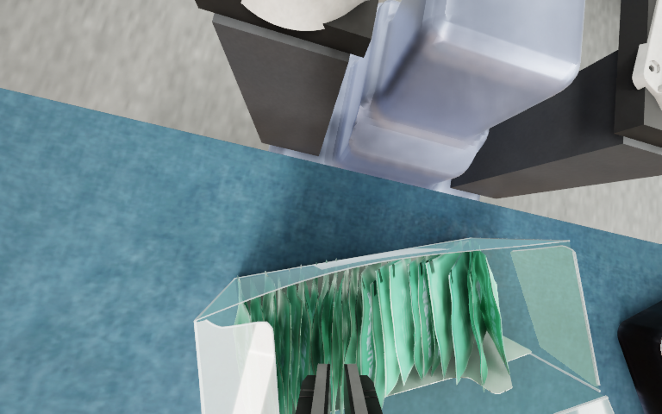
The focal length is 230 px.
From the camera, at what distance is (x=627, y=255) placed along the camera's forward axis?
27.4 cm

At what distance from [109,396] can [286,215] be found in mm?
202

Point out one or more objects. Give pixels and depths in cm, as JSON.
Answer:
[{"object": "green sachet", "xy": [482, 327], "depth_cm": 21.3}]

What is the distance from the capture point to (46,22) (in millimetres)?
868

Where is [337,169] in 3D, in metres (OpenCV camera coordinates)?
(0.006, -0.038, 0.231)

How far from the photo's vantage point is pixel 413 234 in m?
0.237

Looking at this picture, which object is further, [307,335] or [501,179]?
[501,179]

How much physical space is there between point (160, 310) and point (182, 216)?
0.081m

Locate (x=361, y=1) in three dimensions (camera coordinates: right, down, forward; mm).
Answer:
(30, -198, 223)

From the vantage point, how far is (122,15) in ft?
2.988

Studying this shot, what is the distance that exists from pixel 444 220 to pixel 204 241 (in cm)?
23.6

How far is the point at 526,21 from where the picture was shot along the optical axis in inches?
10.11

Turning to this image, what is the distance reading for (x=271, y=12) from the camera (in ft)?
0.675

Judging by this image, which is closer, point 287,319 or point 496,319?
point 287,319

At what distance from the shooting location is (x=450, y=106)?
13.65 inches

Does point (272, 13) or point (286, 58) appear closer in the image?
point (272, 13)

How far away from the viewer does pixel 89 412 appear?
0.601ft

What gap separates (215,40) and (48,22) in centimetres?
58.9
